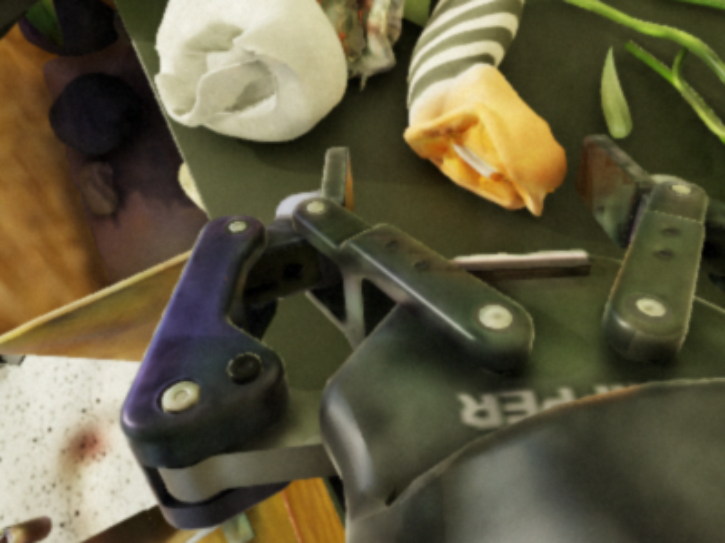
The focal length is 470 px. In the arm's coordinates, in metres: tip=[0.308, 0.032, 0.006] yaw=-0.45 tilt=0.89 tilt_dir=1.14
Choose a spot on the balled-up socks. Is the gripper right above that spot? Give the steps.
Balled-up socks: at (262, 71)
Spot straight below the gripper: (457, 164)
Offset right in the image ≈ -0.072 m
Offset up in the image ≈ 0.034 m
Image right, in the arm's axes = (cos(yaw), sin(yaw)) = (cos(-0.45), sin(-0.45)) = (0.900, -0.435)
Image up, in the arm's axes = (-sin(yaw), cos(yaw)) = (0.435, 0.900)
Move = offset right · image right + offset up · image up = -0.072 · (0.900, -0.435) + 0.034 · (0.435, 0.900) = (-0.050, 0.062) m
Goal = tip + move = (0.308, 0.032) + (-0.050, 0.062) = (0.258, 0.094) m
Distance to move = √((-0.050)² + 0.062²) = 0.080 m
Lined up (within 0.02 m)? 0.080 ≥ 0.02, so no
